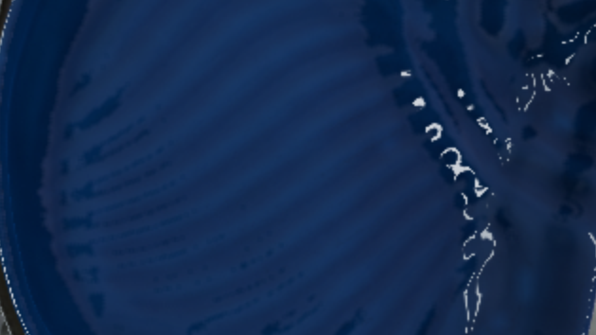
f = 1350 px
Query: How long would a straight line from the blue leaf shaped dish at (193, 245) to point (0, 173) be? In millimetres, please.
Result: 62 mm or so.
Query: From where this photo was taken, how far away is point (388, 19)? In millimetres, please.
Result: The camera is 352 mm from point (388, 19).
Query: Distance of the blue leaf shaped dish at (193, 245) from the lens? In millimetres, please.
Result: The depth is 300 mm.
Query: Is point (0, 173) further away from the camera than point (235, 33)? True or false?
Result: false
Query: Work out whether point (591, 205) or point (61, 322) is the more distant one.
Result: Point (591, 205) is further away.
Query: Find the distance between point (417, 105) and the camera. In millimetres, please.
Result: It's roughly 354 mm from the lens.
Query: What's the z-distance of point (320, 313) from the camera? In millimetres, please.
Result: It's roughly 315 mm from the lens.
